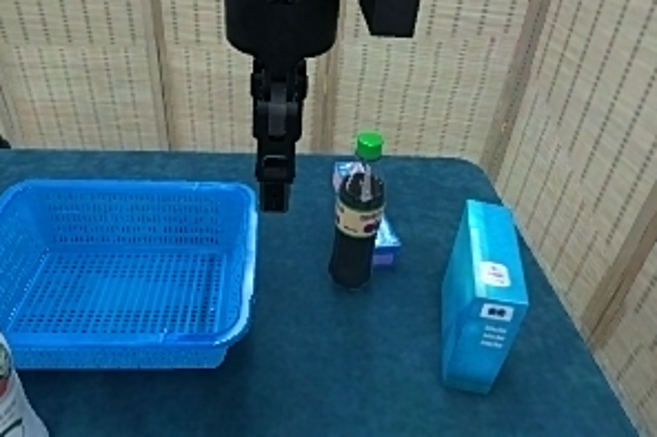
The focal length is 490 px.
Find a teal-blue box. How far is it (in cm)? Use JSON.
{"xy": [493, 276], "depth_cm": 51.1}
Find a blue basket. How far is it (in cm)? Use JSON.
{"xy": [29, 298], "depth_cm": 64.7}
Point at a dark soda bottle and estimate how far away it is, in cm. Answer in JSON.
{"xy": [356, 180], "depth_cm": 59.3}
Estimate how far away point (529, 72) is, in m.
1.19
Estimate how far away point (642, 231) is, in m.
0.88
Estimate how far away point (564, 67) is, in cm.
106.5
